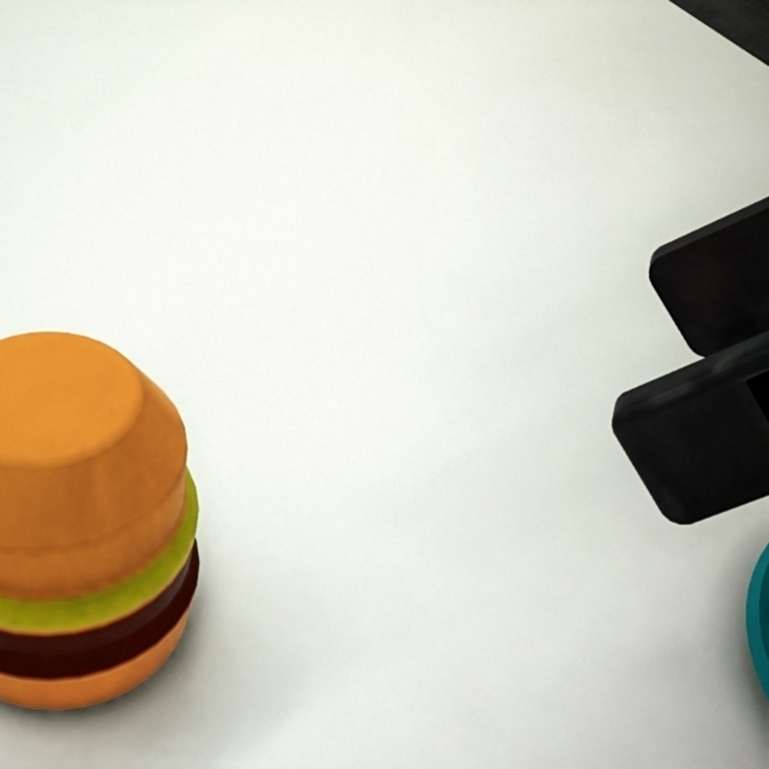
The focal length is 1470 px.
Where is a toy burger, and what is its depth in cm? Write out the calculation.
Pixel: (51, 587)
Edges: (18, 334), (87, 705)
Size in the image = sqrt((87 - 18)**2 + (705 - 334)**2) = 377 px
Actual size ~ 6.9 cm
Distance from the camera = focal length * actual size / size in the image = 1470 * 6.9 / 377 = 26.9 cm
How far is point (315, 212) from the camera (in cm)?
39.7
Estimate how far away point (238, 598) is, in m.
0.297
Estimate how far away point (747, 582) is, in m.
0.303
